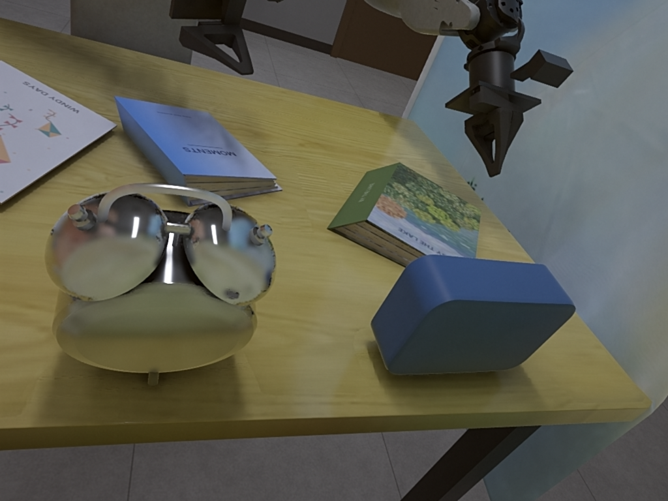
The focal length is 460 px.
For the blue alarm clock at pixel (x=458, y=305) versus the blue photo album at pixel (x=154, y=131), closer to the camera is the blue alarm clock.
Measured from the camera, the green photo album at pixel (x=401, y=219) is 0.512 m away.
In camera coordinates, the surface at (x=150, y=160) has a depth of 0.487 m.
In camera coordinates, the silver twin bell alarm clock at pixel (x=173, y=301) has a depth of 0.227 m.
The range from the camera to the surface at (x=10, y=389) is 0.268 m.
